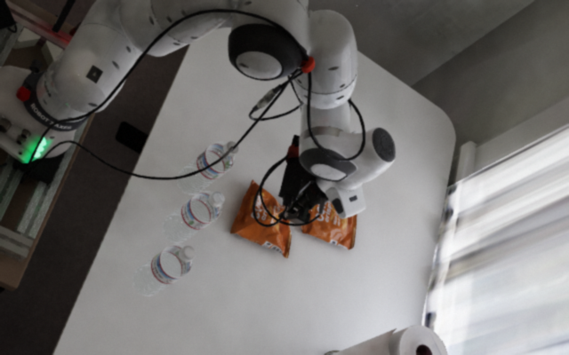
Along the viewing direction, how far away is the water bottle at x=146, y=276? 5.6 ft
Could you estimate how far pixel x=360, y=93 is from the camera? 7.6 ft
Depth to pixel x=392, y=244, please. 7.1 ft
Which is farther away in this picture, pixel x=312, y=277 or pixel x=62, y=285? Pixel x=62, y=285
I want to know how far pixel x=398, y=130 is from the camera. 7.7 ft
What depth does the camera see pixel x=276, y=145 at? 6.9 ft
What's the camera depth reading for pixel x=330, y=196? 5.7 ft
